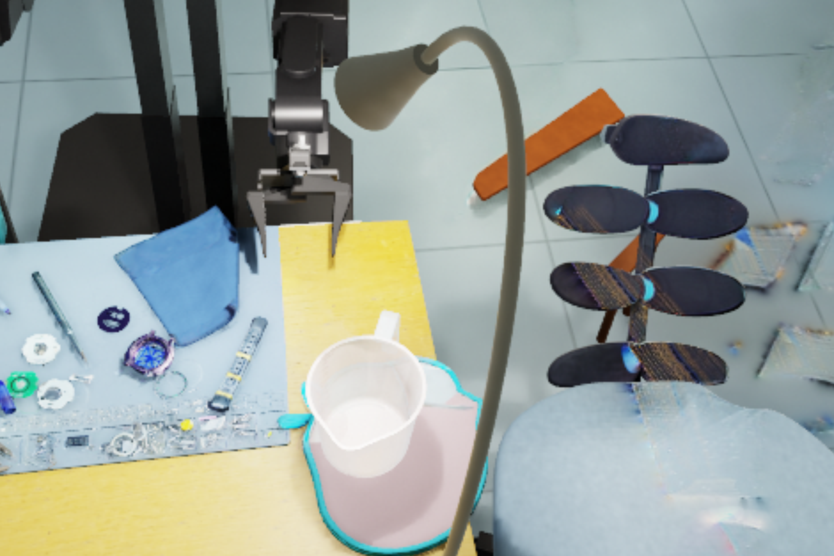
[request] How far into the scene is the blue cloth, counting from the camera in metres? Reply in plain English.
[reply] The z-distance from the camera to the blue cloth is 1.39 m.
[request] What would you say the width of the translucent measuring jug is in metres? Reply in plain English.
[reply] The real-world width of the translucent measuring jug is close to 0.13 m.
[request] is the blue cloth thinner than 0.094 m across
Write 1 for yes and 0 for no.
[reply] 0
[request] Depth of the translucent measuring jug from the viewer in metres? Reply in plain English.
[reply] The translucent measuring jug has a depth from the camera of 1.27 m.
